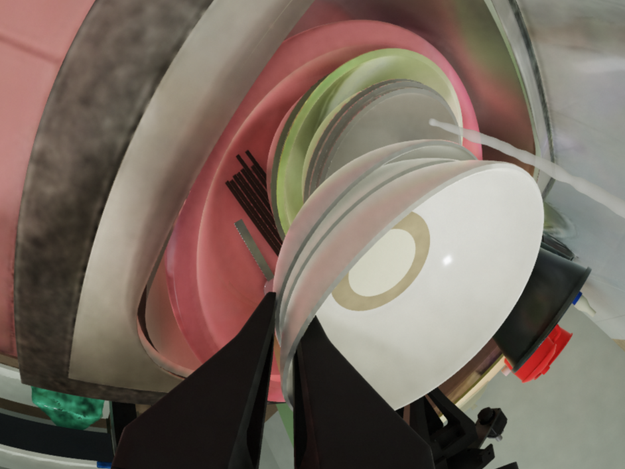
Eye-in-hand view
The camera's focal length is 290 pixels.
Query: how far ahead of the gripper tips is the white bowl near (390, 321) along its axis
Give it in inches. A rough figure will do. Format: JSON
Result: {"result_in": 1}
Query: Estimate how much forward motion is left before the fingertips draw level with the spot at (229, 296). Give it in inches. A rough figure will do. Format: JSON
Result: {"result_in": 5}
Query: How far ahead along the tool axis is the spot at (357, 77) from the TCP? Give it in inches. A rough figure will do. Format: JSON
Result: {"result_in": 6}
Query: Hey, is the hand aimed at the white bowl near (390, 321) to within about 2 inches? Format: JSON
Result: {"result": false}
